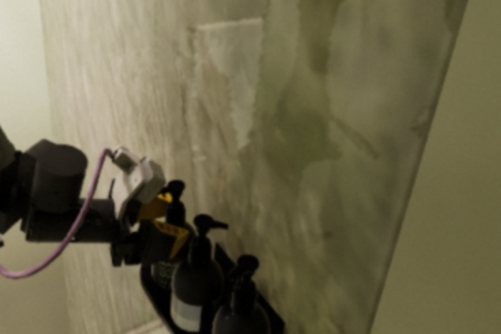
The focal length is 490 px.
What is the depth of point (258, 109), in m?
0.55
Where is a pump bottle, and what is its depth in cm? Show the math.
Position in the image: (191, 293)
Endpoints: (172, 293), (222, 296)
Span in pixels = √((222 − 172)² + (296 − 293)²) = 50 px
True span ≈ 6.4 cm
Distance from the camera = focal length × true span / span in pixels = 490 × 6.4 / 50 = 62.7 cm
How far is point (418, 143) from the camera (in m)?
0.38
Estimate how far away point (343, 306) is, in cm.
48.9
